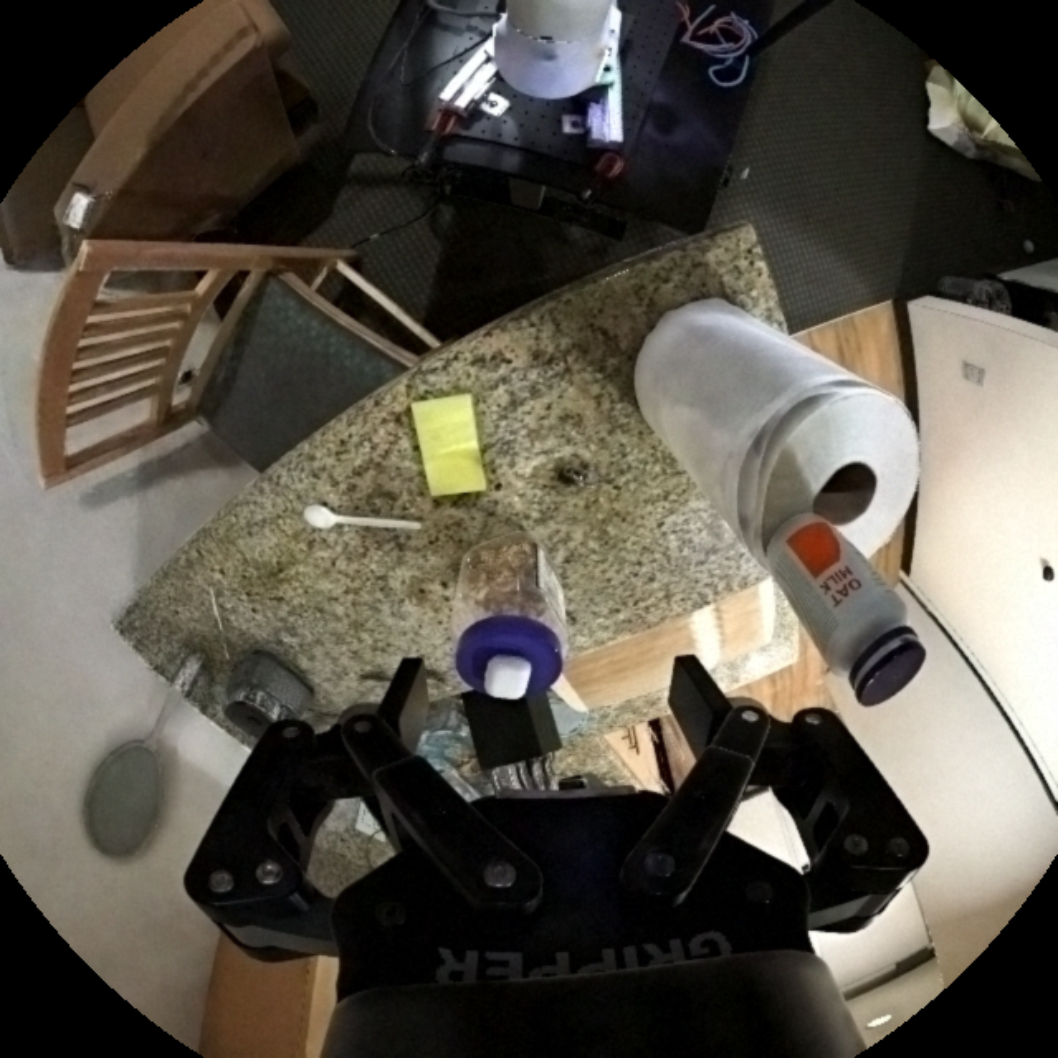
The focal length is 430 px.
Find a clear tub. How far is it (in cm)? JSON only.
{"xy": [509, 559], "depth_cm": 48.2}
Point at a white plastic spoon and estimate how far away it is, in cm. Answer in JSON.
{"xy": [318, 518], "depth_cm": 51.6}
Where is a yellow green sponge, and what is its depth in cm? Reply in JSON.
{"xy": [460, 452], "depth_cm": 46.3}
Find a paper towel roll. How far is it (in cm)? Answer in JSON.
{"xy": [820, 455], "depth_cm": 18.8}
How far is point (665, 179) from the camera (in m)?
0.476
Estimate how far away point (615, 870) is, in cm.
5.7
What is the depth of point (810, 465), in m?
0.191
